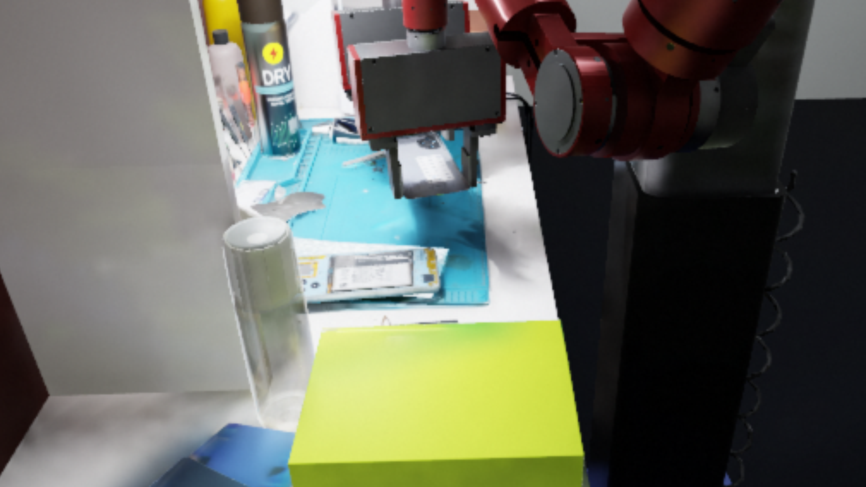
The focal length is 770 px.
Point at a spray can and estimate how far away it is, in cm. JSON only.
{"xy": [264, 71], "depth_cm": 95.6}
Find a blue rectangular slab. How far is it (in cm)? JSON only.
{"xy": [251, 446], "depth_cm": 57.7}
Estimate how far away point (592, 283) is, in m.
2.046
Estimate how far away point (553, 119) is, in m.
0.544
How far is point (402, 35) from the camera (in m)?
0.848
